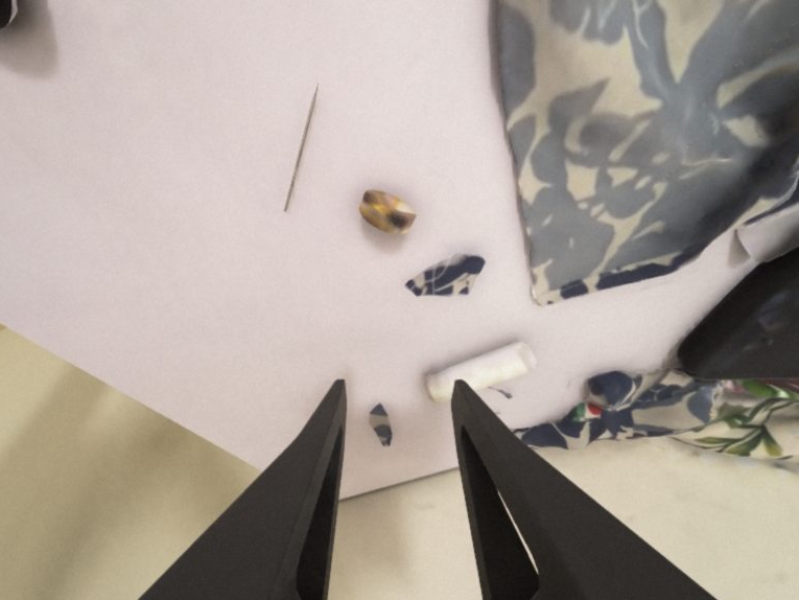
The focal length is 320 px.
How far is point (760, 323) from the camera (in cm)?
16.1
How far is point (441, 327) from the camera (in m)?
0.15
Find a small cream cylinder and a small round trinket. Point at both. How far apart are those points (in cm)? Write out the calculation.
Small cream cylinder: pixel (443, 379), depth ≈ 16.7 cm
Small round trinket: pixel (396, 218), depth ≈ 9.5 cm
Offset across the image ≈ 7.2 cm
Depth offset = 16.7 - 9.5 = 7.2 cm
Distance = √(offset across the image² + depth offset²) = √(7.2² + 7.2²) = 10.2 cm
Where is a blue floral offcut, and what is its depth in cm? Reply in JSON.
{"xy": [656, 415], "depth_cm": 20.7}
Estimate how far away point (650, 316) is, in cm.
16.9
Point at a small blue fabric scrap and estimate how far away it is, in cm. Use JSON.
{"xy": [443, 283], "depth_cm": 13.5}
